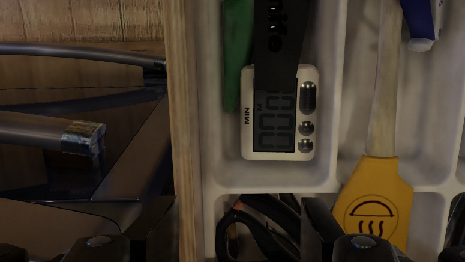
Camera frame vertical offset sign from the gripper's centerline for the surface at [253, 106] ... up
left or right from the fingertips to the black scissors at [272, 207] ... right
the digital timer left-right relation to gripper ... right
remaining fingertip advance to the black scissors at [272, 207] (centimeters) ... 17.7
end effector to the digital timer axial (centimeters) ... 17.6
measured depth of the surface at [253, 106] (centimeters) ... 28.9
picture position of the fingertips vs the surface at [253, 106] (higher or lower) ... lower
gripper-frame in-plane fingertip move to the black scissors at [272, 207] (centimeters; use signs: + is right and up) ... (2.2, -4.7)
